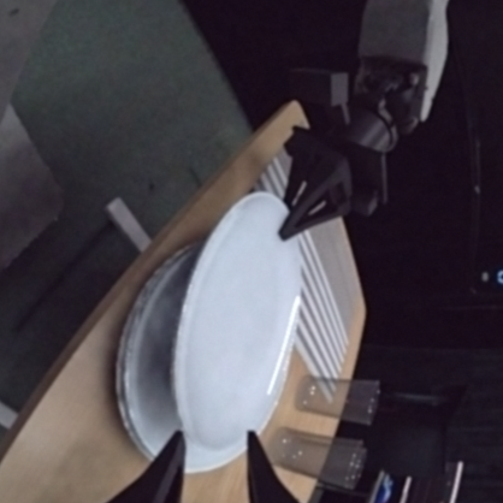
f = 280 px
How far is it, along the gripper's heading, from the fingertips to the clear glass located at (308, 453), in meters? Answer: 0.105
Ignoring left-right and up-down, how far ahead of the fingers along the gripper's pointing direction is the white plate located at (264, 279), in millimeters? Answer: 143
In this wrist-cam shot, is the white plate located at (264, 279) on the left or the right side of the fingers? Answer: right
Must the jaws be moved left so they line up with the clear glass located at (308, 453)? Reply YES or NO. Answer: NO
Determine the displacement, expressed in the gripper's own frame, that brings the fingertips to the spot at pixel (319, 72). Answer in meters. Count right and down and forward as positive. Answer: 0.070, -0.183, 0.124
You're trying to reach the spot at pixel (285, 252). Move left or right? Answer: right
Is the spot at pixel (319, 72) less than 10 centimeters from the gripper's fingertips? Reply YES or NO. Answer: NO
